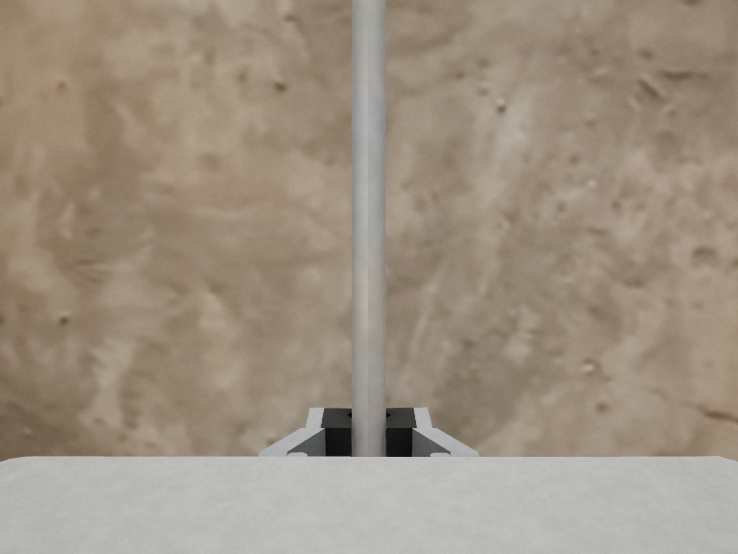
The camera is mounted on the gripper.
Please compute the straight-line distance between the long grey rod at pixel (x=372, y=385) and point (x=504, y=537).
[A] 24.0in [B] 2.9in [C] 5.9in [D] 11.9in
[B] 2.9in
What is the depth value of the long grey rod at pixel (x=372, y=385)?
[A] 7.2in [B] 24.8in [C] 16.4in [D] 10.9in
[A] 7.2in
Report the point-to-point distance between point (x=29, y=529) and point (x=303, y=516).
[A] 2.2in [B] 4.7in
[A] 2.2in
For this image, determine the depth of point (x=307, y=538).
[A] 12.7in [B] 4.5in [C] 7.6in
[B] 4.5in
